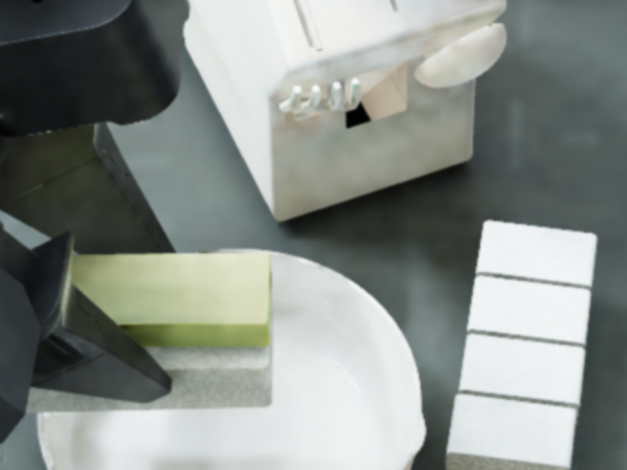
[INFO] camera range to the white block seen at column 508, row 253 (m): 0.62
[INFO] the white block seen at column 508, row 253 to the spot at pixel column 63, row 124 dist (m): 0.20
[INFO] direct distance the spot at pixel column 322, row 72–the spot at pixel column 60, row 157 (m): 0.09
[INFO] camera-nearest of the spot at pixel column 322, row 72 and the spot at pixel column 572, row 10: spot at pixel column 322, row 72
[INFO] the spot at pixel column 83, row 184 camera range (m): 0.55
[INFO] the spot at pixel column 63, row 124 z-depth (m): 0.47
[INFO] the spot at pixel column 60, row 157/the spot at pixel column 346, row 169 farther from lens: spot at pixel column 346, row 169
[INFO] the spot at pixel column 186, row 136 distance to camera (m): 0.70
